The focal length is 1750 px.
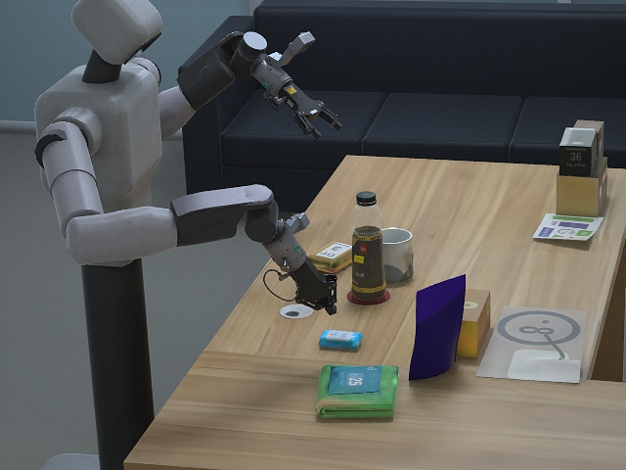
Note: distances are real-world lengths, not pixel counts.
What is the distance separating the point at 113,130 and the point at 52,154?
0.186m

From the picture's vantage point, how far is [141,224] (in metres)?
3.162

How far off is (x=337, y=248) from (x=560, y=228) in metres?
0.535

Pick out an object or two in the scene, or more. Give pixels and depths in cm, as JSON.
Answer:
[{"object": "black box", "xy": [575, 143], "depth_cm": 405.3}, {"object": "teal sachet", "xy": [358, 375], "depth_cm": 330.3}, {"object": "white printed leaflet", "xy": [550, 220], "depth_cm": 407.7}, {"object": "clear plastic bottle", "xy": [362, 276], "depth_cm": 367.2}, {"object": "small light blue pack", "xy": [351, 340], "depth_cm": 347.6}, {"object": "flat grey rectangular sheet", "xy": [536, 339], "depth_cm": 349.0}]

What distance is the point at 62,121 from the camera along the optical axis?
11.144 feet

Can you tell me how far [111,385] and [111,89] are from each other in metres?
0.669

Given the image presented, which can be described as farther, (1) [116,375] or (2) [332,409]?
(1) [116,375]

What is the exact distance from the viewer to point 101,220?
3155 mm

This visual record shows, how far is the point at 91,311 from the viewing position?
3718mm

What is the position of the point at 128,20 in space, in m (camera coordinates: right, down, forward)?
(-0.364, -0.424, 3.456)

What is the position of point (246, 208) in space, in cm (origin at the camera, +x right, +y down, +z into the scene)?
(-12.1, -4.9, 321.1)

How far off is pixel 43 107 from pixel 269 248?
57.5 cm

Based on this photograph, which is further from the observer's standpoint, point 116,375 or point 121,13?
point 116,375

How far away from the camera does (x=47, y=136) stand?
3351 millimetres

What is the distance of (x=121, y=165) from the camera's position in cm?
350.4

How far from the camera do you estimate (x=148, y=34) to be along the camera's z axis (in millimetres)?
3486

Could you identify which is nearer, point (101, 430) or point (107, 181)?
point (107, 181)

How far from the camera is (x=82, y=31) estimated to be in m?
3.485
